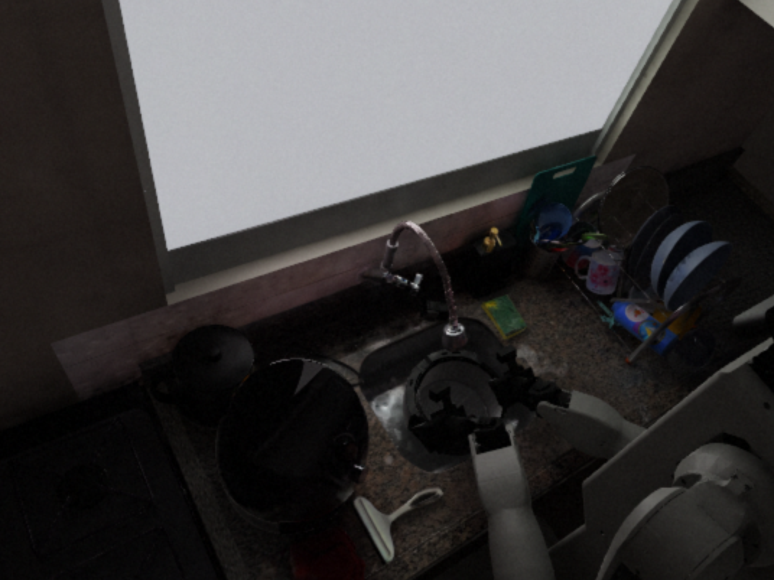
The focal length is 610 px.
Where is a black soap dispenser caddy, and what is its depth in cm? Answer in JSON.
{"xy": [480, 273], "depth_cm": 155.5}
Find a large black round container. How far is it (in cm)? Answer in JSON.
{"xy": [269, 450], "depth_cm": 94.2}
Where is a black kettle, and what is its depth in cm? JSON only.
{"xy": [221, 368], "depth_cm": 112.6}
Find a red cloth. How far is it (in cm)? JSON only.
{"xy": [344, 576], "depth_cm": 110.8}
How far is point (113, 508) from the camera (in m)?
1.054
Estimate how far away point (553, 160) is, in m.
1.554
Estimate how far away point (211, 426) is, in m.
1.192
